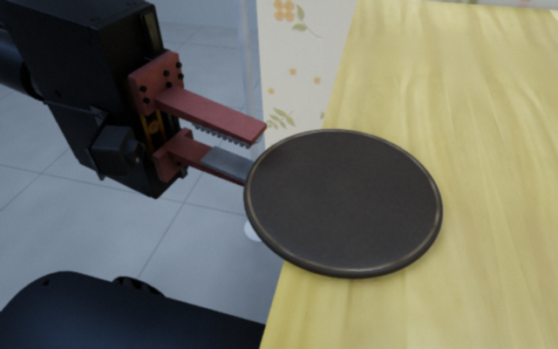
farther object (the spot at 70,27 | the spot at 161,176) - The spot at 161,176
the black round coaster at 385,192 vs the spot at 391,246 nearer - The spot at 391,246
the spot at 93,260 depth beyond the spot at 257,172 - 811mm
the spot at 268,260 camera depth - 1002mm
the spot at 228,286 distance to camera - 945mm
